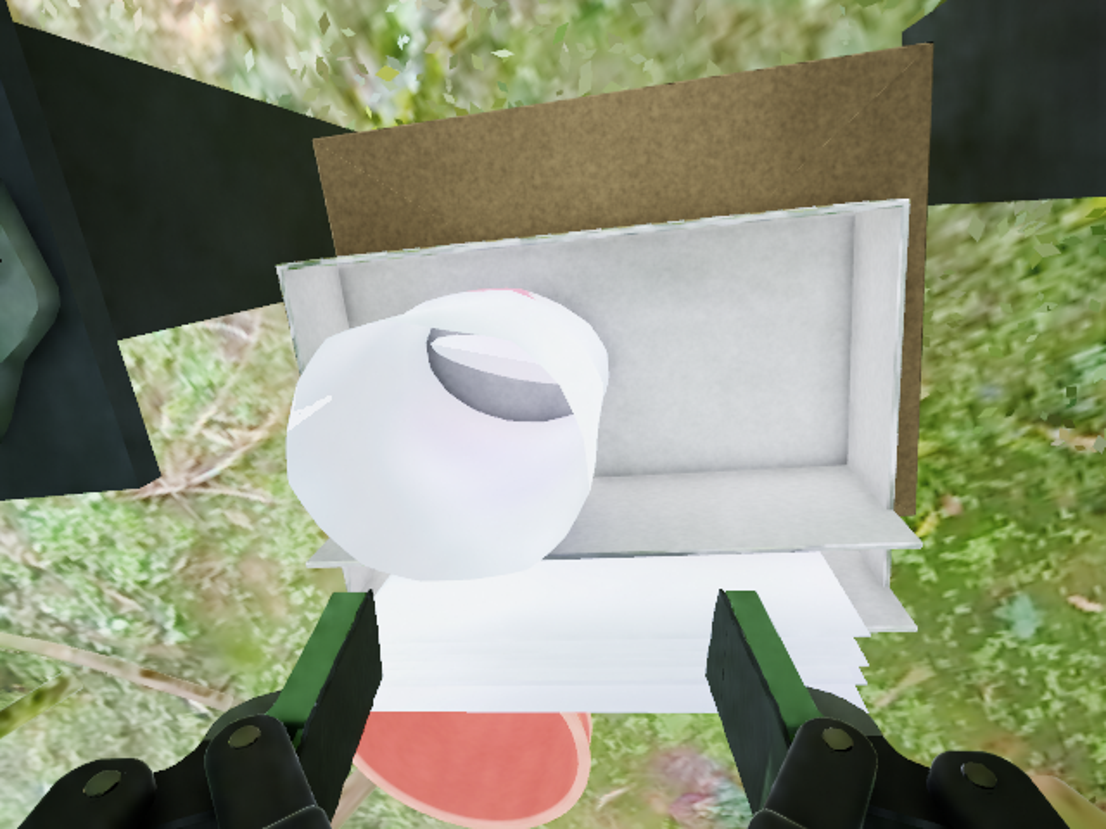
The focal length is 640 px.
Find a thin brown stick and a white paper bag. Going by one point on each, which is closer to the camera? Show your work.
Thin brown stick: at (204, 698), depth ~ 106.6 cm
White paper bag: at (491, 517), depth ~ 25.7 cm
Comparison: 25.7 < 106.6
Closer to the camera: white paper bag
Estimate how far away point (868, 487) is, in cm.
30.7
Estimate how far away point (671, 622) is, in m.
0.226
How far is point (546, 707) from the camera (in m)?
0.233
